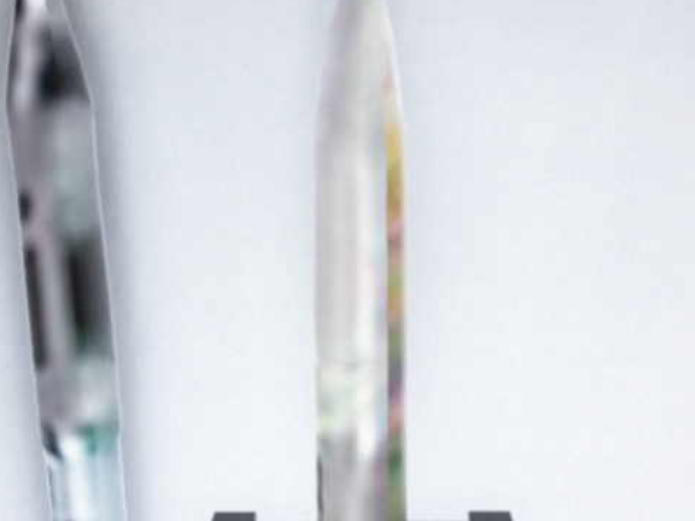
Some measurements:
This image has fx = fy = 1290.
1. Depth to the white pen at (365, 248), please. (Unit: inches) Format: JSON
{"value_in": 4.7}
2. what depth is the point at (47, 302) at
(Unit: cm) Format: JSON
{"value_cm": 15.3}
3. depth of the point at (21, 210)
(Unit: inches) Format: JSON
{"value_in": 5.9}
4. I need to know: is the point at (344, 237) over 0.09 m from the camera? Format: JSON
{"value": true}
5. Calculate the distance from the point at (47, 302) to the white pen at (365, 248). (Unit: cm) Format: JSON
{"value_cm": 5.0}
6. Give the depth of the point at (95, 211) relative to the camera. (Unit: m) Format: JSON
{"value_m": 0.152}
